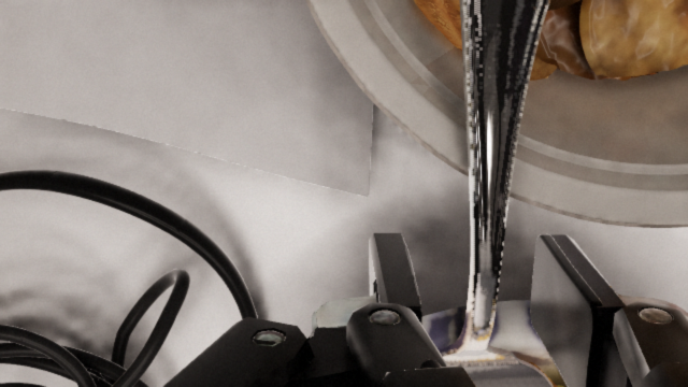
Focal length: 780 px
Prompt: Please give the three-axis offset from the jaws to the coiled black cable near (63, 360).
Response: left by 9.7 cm / down by 3.2 cm / forward by 2.0 cm

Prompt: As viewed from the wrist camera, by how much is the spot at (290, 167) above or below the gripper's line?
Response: up by 1.2 cm

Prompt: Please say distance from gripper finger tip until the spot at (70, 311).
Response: 12.3 cm

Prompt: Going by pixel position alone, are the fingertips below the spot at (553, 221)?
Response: yes

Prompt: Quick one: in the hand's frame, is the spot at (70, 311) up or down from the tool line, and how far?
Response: down by 3.5 cm

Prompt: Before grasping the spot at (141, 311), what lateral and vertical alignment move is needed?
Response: left by 8.3 cm / down by 3.2 cm

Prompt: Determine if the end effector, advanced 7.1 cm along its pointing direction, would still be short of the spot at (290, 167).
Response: no

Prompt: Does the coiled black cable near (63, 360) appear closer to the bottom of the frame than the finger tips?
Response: yes

